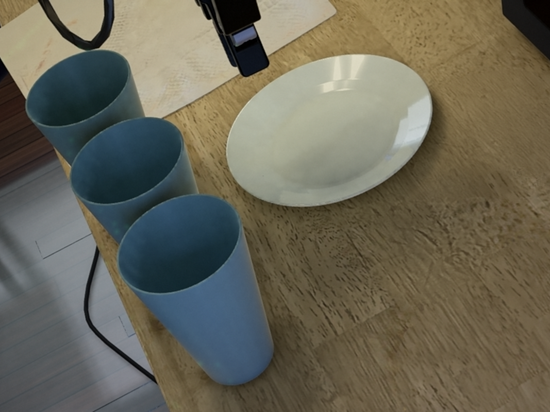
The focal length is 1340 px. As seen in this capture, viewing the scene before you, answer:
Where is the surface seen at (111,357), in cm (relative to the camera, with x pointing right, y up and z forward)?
(-27.7, -25.7, 226.6)

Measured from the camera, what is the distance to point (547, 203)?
0.980m

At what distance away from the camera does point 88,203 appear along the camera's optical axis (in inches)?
36.98

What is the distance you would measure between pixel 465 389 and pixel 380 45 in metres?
0.377

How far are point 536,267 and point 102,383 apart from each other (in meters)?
1.394

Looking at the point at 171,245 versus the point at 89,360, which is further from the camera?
the point at 89,360

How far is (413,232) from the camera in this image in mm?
1001

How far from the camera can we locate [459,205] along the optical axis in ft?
3.298

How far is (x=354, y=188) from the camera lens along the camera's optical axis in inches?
40.59

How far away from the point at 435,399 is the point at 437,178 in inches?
8.03

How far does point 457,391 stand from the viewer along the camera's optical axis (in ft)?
2.926

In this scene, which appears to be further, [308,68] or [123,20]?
[123,20]

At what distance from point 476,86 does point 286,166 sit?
0.546 ft

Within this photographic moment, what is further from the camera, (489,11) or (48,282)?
(48,282)

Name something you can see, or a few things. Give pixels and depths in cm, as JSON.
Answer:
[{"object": "white plate", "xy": [308, 135], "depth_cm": 110.2}]

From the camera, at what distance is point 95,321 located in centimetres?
233.6

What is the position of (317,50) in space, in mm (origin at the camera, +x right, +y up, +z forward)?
(37, 137, 1183)

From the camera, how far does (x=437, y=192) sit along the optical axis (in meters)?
1.021
